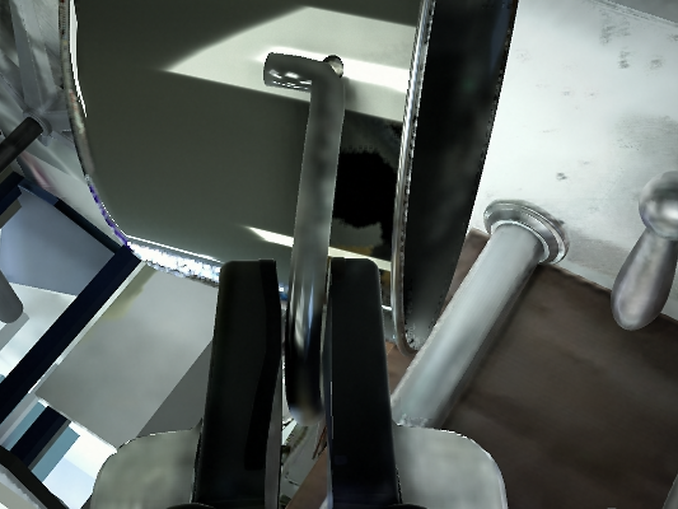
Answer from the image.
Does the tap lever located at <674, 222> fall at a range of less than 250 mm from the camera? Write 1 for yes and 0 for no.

0

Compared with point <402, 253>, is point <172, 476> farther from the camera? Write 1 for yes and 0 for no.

0

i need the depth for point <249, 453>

97 mm, roughly.

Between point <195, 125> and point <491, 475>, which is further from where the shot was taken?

point <195, 125>

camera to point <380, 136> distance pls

Looks like 122 mm.

